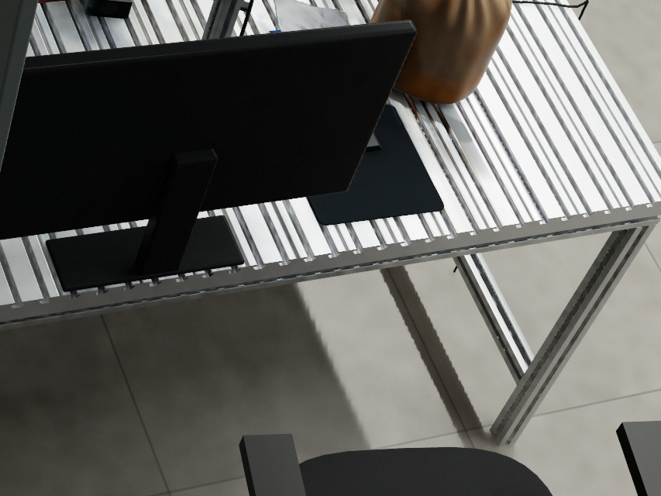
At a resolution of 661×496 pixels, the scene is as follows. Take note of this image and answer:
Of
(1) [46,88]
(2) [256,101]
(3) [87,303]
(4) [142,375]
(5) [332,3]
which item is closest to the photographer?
(1) [46,88]

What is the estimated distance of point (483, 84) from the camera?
308.1 centimetres

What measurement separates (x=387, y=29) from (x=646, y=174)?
769mm

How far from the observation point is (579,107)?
10.202 feet

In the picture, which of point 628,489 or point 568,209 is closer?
point 568,209

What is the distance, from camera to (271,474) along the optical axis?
2575mm

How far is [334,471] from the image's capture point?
9.412 ft

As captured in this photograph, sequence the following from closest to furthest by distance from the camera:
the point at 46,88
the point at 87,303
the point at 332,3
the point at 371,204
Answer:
1. the point at 46,88
2. the point at 87,303
3. the point at 371,204
4. the point at 332,3

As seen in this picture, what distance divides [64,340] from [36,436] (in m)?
0.215

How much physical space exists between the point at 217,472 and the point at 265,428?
0.453 ft

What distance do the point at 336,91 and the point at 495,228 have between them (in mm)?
501

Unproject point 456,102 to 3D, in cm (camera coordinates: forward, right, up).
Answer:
(305.3, 20.0, 23.2)

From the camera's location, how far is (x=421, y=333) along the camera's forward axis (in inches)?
146.02

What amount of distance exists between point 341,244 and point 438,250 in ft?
0.579

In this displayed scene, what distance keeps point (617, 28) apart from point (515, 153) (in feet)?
4.990

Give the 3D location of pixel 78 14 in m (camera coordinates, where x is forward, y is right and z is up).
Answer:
(2.928, -0.385, 0.357)

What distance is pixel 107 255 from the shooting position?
2647 millimetres

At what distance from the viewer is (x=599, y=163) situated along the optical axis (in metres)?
3.042

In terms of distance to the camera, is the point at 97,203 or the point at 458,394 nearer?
the point at 97,203

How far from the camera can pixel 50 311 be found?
2615mm

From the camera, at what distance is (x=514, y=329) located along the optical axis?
3527mm

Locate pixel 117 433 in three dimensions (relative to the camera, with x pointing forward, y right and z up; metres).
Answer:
(3.379, -0.376, -0.327)

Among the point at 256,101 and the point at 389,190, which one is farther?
the point at 389,190
